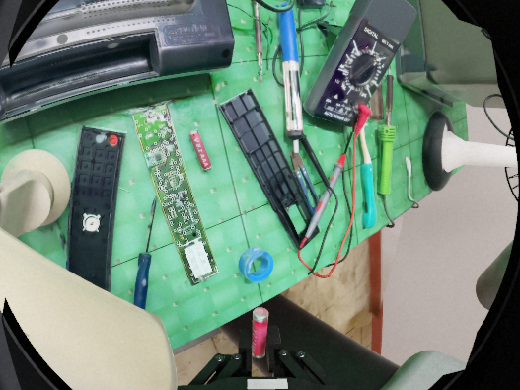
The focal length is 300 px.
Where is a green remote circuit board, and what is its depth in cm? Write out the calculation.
Location: (172, 199)
Edge pixels: (158, 200), (192, 190)
Size in the image = sqrt((192 - 158)**2 + (200 - 190)**2) = 35 px
True size ~ 3.6 cm
Depth = focal length * true size / size in the image = 300 * 3.6 / 35 = 30.9 cm
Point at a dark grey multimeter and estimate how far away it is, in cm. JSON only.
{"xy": [340, 98], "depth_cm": 34.4}
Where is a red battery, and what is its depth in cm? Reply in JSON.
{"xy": [258, 315], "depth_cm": 17.1}
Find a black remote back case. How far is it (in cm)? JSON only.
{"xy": [265, 145], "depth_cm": 34.3}
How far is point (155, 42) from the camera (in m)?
0.211
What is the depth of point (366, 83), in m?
0.342
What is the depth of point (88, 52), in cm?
20.2
